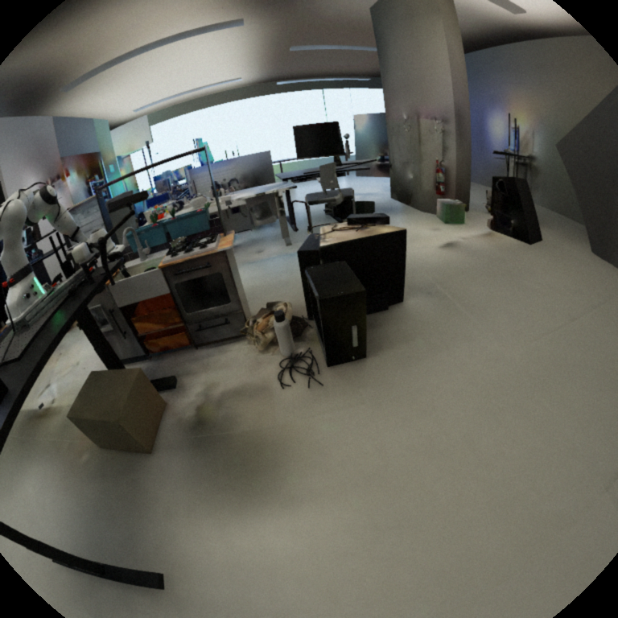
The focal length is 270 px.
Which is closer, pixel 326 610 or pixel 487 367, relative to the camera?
pixel 326 610

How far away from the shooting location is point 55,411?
1.141 metres

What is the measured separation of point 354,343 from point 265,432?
552 mm

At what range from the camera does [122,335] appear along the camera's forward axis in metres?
1.313

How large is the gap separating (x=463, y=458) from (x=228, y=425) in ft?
3.178

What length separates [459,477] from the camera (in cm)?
73.0

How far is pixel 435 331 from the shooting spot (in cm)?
138.5

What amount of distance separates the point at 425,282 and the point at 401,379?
0.913 meters

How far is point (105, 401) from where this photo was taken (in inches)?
34.63

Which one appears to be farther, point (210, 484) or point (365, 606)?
point (210, 484)

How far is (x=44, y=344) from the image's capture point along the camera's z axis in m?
0.502

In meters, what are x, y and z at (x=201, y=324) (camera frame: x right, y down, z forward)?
(-0.605, 0.088, 1.445)

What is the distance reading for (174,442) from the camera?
1.003 metres

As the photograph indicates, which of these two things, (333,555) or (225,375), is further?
(225,375)

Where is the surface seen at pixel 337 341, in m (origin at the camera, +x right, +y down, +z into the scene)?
(0.128, 0.147, 1.210)

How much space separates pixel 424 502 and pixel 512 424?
50.7 centimetres

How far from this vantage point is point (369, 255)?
1.392 metres
